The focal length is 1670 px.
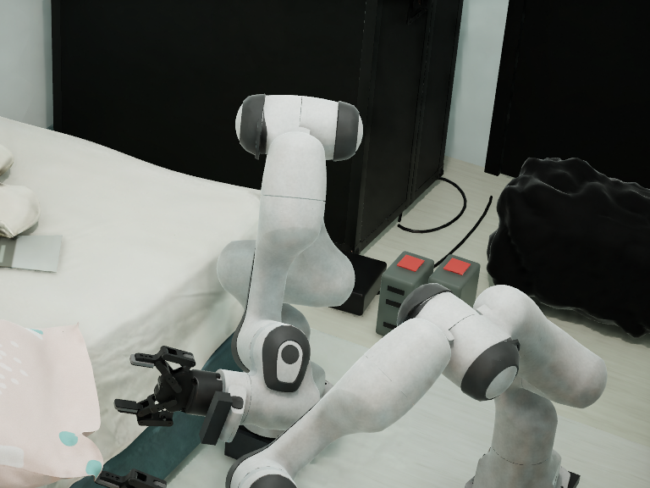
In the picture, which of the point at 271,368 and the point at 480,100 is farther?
the point at 480,100

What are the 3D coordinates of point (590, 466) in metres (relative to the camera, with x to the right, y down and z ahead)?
(0.532, 0.446, 3.356)

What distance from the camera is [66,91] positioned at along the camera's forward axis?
4.12 meters

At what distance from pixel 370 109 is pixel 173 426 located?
94.4 cm

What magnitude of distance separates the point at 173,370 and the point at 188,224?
54.5cm

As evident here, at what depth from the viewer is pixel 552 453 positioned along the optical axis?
310.0 cm

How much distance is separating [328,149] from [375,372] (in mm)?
502

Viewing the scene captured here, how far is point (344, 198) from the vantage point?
3.85 m

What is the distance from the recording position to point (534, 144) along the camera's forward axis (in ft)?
13.95

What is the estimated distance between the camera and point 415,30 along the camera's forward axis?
381.4cm

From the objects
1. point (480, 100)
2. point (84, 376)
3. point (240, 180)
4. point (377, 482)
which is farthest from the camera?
point (480, 100)

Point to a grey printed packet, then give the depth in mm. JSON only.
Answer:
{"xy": [18, 252], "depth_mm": 3052}

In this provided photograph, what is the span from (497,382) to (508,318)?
125mm

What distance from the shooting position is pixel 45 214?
10.497ft

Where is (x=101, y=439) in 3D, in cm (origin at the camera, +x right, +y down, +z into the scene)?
(-38.8, 33.9, 290.2)

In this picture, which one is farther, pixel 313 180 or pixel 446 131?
pixel 446 131

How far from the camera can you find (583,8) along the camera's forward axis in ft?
13.20

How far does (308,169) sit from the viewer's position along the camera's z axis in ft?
9.12
